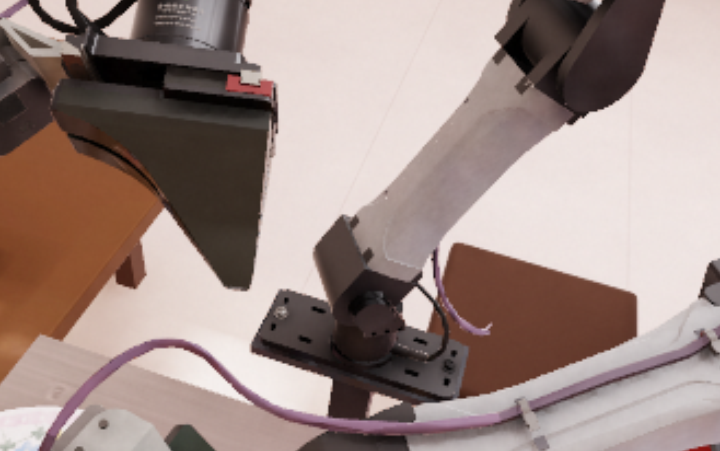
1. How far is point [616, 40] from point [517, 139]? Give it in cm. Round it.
Looks like 10 cm.
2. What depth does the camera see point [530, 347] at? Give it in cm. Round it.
Roughly 110 cm.
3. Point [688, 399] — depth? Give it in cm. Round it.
Somewhere near 32 cm.
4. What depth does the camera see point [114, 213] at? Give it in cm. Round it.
It's roughly 100 cm from the lens.
